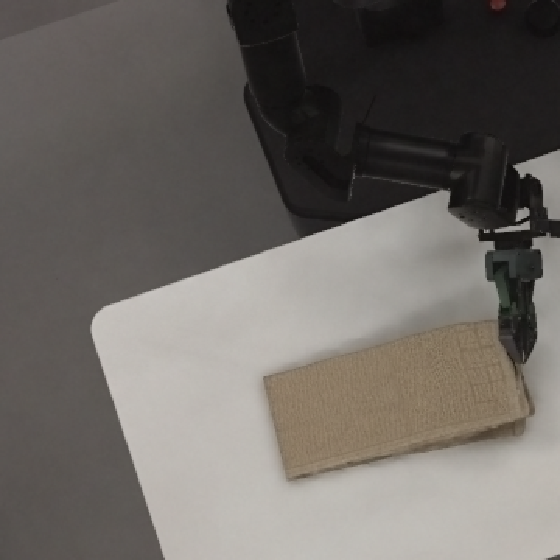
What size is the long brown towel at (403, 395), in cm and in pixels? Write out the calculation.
Real size ≈ 39.7 cm
Endpoints: (274, 422), (522, 372)
Size in the image = √((522 - 274)² + (422 - 372)²) = 253 px
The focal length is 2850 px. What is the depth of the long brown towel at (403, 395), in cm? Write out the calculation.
Distance = focal length × real size / size in the image = 2850 × 39.7 / 253 = 447.2 cm
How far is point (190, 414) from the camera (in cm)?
443.0
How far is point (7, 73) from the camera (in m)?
5.371
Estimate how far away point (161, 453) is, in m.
4.418
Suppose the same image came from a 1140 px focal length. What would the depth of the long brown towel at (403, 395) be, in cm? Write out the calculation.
Distance = focal length × real size / size in the image = 1140 × 39.7 / 253 = 178.9 cm
